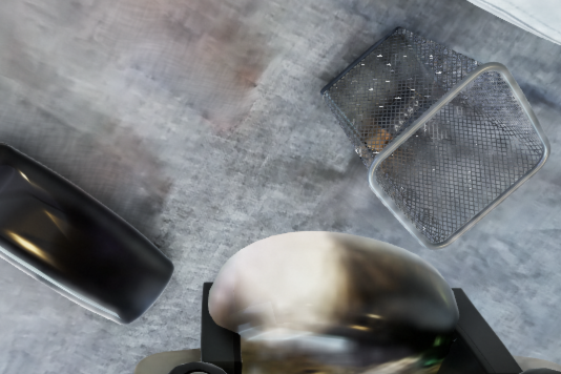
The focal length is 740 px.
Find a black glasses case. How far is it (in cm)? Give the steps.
Location: (30, 229)
Edges: (31, 277), (87, 193)
Apparent size = sqrt((87 - 31)^2 + (277 - 193)^2) = 101 px
Real size: about 6.3 cm
Distance from the camera = focal length * real size / apparent size = 740 * 6.3 / 101 = 46.2 cm
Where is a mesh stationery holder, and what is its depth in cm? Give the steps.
Location: (368, 81)
Edges: (370, 46), (501, 202)
Apparent size = sqrt((501 - 370)^2 + (202 - 46)^2) = 204 px
Real size: about 13.3 cm
Distance from the camera = focal length * real size / apparent size = 740 * 13.3 / 204 = 48.2 cm
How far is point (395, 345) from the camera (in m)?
0.138
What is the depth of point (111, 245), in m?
0.470
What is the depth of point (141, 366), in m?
0.134
